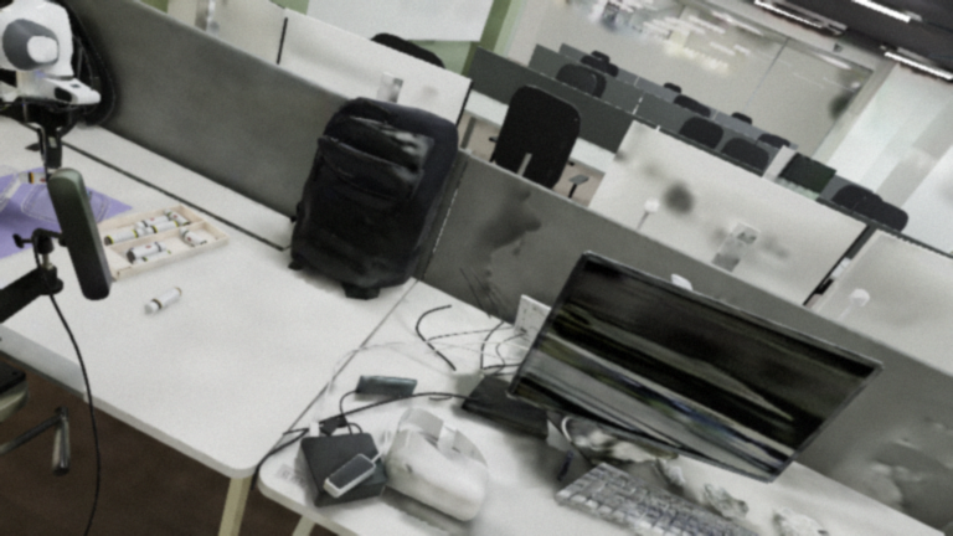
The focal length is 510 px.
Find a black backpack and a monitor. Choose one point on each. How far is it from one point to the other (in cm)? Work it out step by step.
Black backpack: at (362, 180), depth ≈ 121.9 cm
Monitor: at (751, 377), depth ≈ 98.8 cm
Gap in the image plane ≈ 90.9 cm
Depth gap = 121.9 - 98.8 = 23.1 cm
Straight-line distance = √(gap in the image plane² + depth gap²) = √(90.9² + 23.1²) = 93.8 cm
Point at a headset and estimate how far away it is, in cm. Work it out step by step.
Location: (425, 477)
Edge pixels: (392, 440), (487, 485)
Size in pixels = √((487 - 392)² + (485 - 440)²) = 105 px
Actual size ≈ 18.3 cm
Depth = focal length · actual size / size in pixels = 510 · 18.3 / 105 = 88.9 cm
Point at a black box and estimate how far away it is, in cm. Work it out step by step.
Location: (333, 458)
Edge pixels: (302, 473), (376, 448)
Size in pixels = √((376 - 302)² + (473 - 448)²) = 78 px
Actual size ≈ 12.7 cm
Depth = focal length · actual size / size in pixels = 510 · 12.7 / 78 = 83.0 cm
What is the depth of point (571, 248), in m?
1.35
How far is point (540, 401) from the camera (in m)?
1.07
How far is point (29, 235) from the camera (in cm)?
108.3
